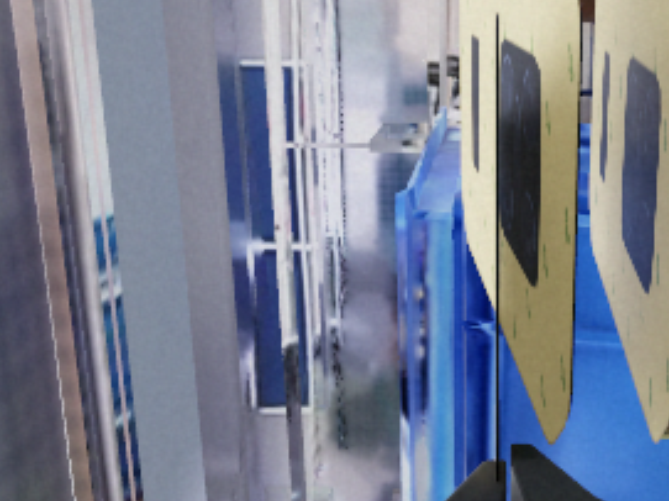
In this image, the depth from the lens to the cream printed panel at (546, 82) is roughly 14 centimetres.
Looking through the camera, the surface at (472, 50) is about 24 centimetres away.
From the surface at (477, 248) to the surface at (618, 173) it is 5 centimetres.
